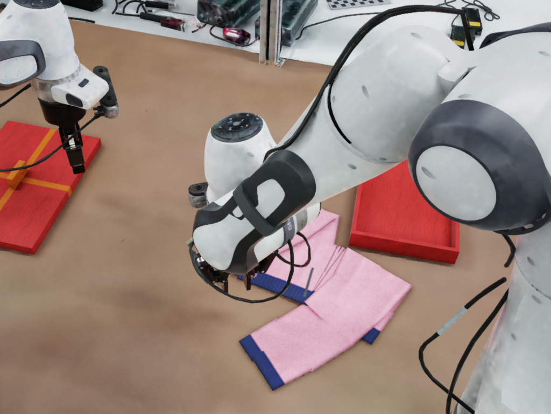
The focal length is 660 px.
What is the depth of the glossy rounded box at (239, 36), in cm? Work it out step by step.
Real size ≈ 8.0 cm
Edge pixels: (222, 30), (251, 40)
Apparent size = √((251 − 222)² + (40 − 30)²) = 31 px
Depth = focal length × real size ÷ apparent size = 660 × 8.0 ÷ 31 = 170.3 cm
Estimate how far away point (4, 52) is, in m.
0.997
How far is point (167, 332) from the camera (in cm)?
115.5
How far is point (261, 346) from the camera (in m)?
1.141
